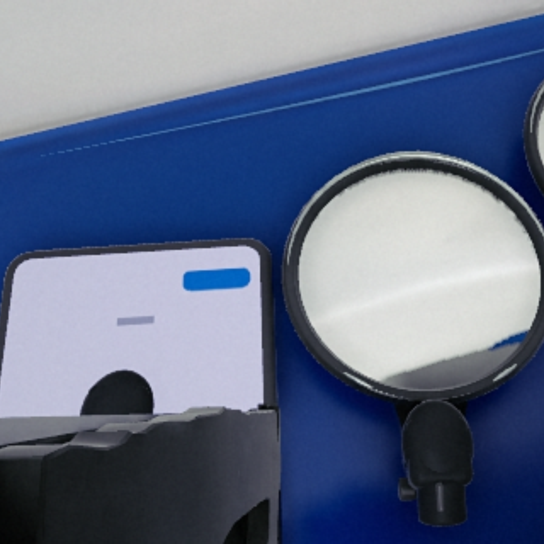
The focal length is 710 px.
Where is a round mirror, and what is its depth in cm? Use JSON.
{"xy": [422, 283], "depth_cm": 20.5}
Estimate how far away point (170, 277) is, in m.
0.21
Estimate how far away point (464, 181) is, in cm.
22.1
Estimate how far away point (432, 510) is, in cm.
17.6
